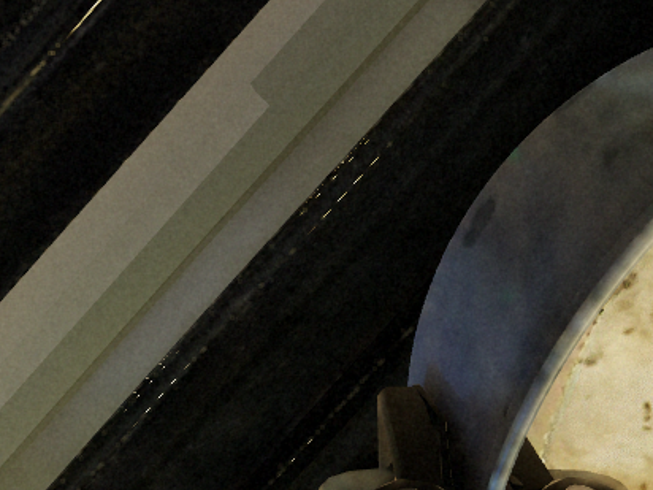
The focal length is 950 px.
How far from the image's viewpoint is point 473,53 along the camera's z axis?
41.5 cm

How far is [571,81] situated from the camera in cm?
53.2

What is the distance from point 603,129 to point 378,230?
12.74 inches

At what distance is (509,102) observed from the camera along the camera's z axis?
48.4 centimetres

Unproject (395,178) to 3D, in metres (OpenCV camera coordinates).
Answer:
(0.032, -0.031, 0.447)

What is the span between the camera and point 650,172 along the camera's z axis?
133 millimetres

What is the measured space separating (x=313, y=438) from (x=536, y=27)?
0.323 meters

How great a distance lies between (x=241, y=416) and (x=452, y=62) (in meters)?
0.224

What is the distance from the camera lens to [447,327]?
0.538 feet

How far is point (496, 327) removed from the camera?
146 mm

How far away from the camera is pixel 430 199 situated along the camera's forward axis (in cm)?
49.8

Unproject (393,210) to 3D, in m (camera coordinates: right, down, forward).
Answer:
(0.033, -0.017, 0.472)

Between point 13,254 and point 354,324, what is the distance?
286 millimetres

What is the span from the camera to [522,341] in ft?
0.448

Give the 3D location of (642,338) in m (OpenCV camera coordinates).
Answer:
(0.067, 0.020, 0.204)

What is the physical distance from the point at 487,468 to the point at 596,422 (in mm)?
86

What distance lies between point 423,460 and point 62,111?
16.1cm

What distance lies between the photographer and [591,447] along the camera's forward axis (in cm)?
21.2
